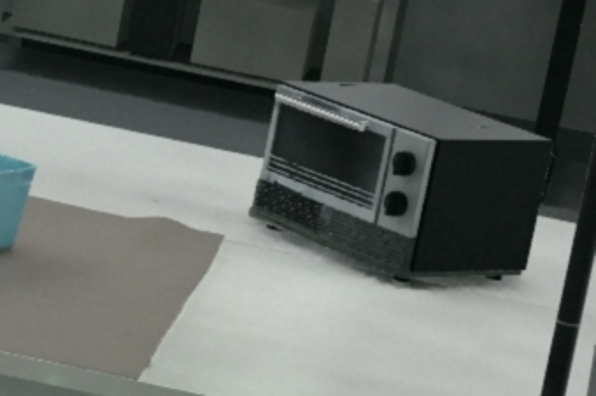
The oven width?
(a) 0.1 metres (b) 0.3 metres (c) 0.2 metres (d) 0.4 metres
=> (d) 0.4 metres
Depth estimate for the oven, please.
(a) 20.2 metres (b) 12.5 metres (c) 7.7 metres (d) 4.8 metres
=> (d) 4.8 metres
